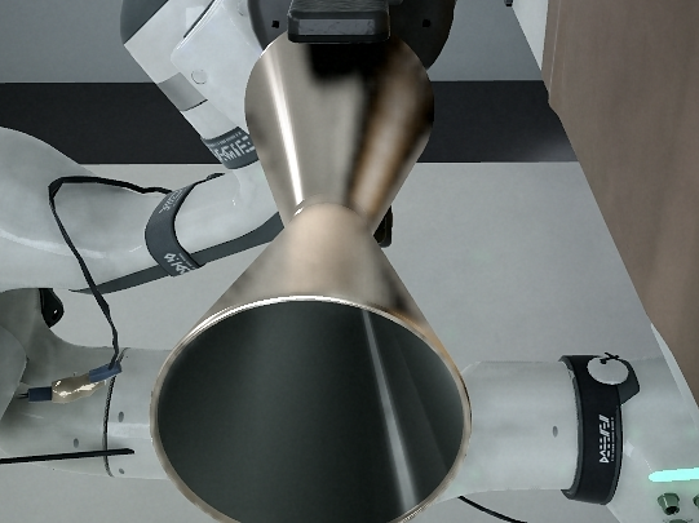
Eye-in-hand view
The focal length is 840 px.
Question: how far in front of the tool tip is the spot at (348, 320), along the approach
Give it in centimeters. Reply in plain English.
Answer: The forward distance from the fingertips along the gripper's pointing direction to the spot at (348, 320) is 3.7 centimeters.

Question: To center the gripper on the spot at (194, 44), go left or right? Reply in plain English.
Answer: From the hand's current position, the spot at (194, 44) is to the left.

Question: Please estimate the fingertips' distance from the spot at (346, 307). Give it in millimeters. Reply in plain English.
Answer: The separation between the fingertips and the spot at (346, 307) measures 40 millimeters.

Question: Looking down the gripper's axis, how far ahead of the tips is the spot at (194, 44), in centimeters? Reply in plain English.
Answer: Only counting the approach direction, the spot at (194, 44) is forward of the fingertip plane by 27.5 centimeters.

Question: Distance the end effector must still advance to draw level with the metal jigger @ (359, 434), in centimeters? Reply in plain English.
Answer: The approach depth from the fingertips to the metal jigger @ (359, 434) is about 1.6 centimeters.

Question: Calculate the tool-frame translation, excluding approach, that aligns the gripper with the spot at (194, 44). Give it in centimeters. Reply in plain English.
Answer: The sideways and vertical offset from the gripper's axis to the spot at (194, 44) is 7.5 centimeters to the left and 2.0 centimeters down.

